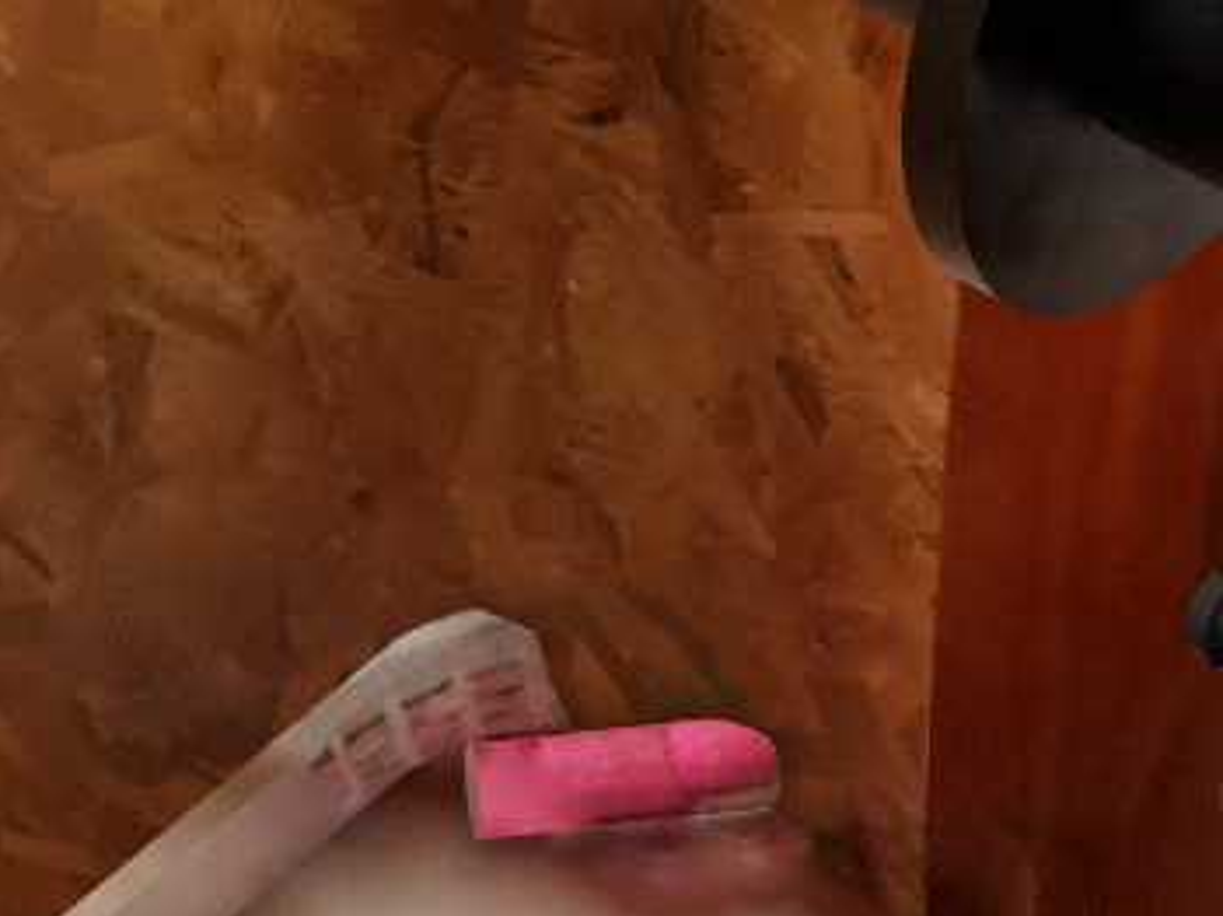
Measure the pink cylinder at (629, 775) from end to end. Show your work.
Physical size ≈ 10.3 cm
Edges: (468, 792), (778, 760)
Size in pixels = sqrt((778 - 468)^2 + (792 - 760)^2) = 312 px
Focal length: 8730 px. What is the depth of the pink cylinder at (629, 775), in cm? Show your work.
Distance from the camera = focal length * physical size / size in pixels = 8730 * 10.3 / 312 = 288.2 cm
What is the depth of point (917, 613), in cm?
280.5
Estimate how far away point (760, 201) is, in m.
2.737
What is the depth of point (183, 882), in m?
2.828
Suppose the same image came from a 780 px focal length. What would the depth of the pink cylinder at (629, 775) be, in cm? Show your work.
Distance from the camera = focal length * physical size / size in pixels = 780 * 10.3 / 312 = 25.8 cm
